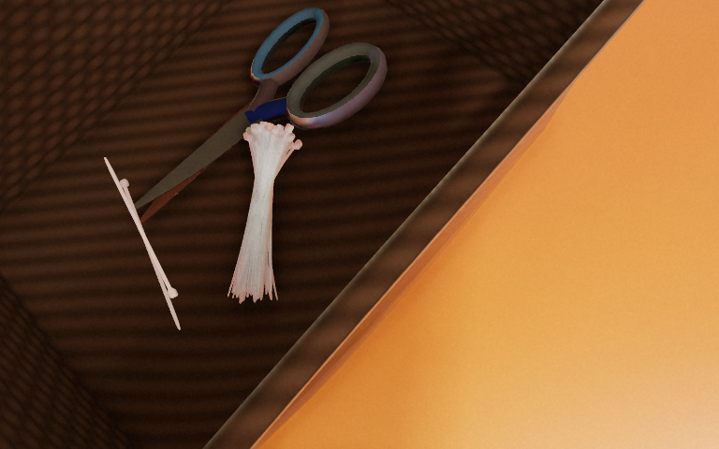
1. Find the depth of the white zip tie @ (173, 294). No need to be exact.
31 centimeters
2. Find the distance between the scissors @ (359, 98) and the white zip tie @ (173, 294). No need to be exact.
15 centimeters
3. Give the depth of the scissors @ (359, 98) relative to the camera. No need to be exact.
33 centimeters
